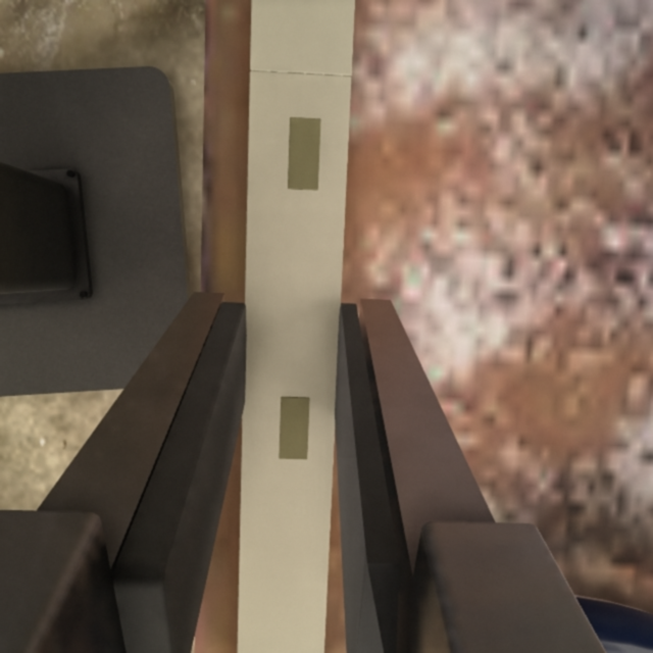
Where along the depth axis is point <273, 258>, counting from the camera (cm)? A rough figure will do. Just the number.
7

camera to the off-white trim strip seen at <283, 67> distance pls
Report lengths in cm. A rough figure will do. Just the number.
7

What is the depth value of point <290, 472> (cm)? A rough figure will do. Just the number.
7

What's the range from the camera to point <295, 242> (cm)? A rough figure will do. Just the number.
7

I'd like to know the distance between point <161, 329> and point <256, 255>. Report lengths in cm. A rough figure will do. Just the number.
79

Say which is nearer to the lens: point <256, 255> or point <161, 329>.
point <256, 255>

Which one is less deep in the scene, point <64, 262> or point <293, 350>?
point <293, 350>

